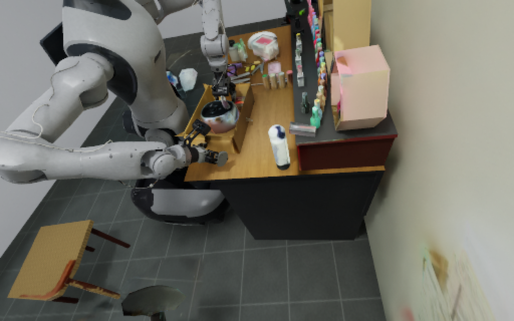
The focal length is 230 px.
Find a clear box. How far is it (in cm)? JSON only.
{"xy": [292, 127], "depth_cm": 72.2}
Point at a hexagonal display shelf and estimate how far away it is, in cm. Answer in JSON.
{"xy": [368, 79], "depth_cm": 54.5}
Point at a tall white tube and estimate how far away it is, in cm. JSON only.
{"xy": [284, 159], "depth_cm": 81.2}
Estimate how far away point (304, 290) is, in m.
1.327
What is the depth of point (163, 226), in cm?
177.9
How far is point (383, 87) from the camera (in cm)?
54.7
